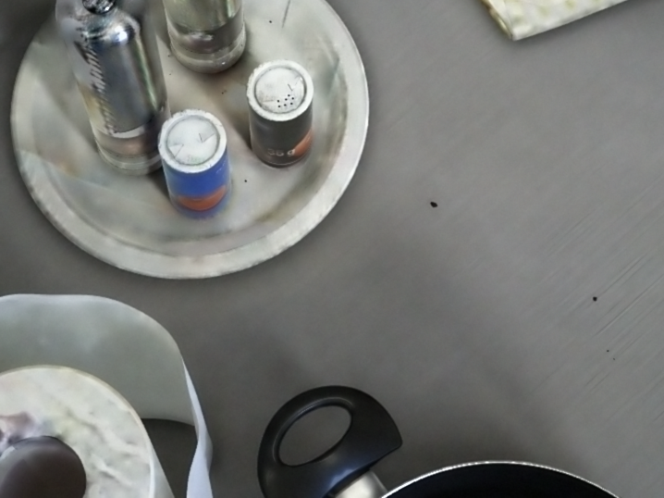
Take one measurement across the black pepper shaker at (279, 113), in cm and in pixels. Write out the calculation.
Real span: about 3.9 cm
Edges: (249, 113), (312, 113)
Span in pixels = 312 - 249 = 63 px
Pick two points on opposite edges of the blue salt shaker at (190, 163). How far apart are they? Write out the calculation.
Real span: about 3.9 cm
Edges: (163, 168), (228, 157)
Span in pixels = sqrt((228 - 163)^2 + (168 - 157)^2) = 66 px
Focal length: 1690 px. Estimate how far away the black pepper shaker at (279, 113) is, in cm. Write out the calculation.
Distance from the camera = focal length * real span / span in pixels = 1690 * 3.9 / 63 = 104.6 cm
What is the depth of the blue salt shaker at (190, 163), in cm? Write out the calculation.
Distance from the camera = focal length * real span / span in pixels = 1690 * 3.9 / 66 = 99.9 cm
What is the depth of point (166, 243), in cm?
106.8
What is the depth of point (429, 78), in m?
1.140
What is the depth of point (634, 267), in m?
1.098
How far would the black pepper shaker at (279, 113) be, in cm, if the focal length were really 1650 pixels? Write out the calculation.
Distance from the camera = focal length * real span / span in pixels = 1650 * 3.9 / 63 = 102.1 cm
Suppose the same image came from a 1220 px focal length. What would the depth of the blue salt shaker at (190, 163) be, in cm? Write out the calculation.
Distance from the camera = focal length * real span / span in pixels = 1220 * 3.9 / 66 = 72.1 cm
